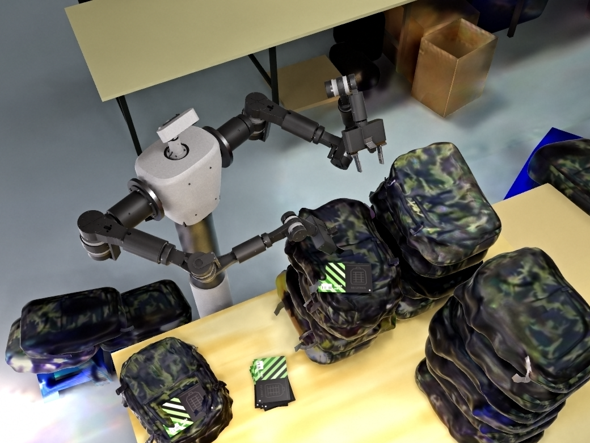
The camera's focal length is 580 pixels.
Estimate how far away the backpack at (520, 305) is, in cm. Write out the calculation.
Physical span ~ 46.7 cm
Opposite edges: (485, 261), (582, 381)
Span in pixels = sqrt((582 - 485)**2 + (381 - 261)**2) = 154 px
Distance = focal length * physical span / span in pixels = 580 * 46.7 / 154 = 175.9 cm
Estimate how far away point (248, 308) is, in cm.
263.3
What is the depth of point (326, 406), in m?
2.341
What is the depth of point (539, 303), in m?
1.847
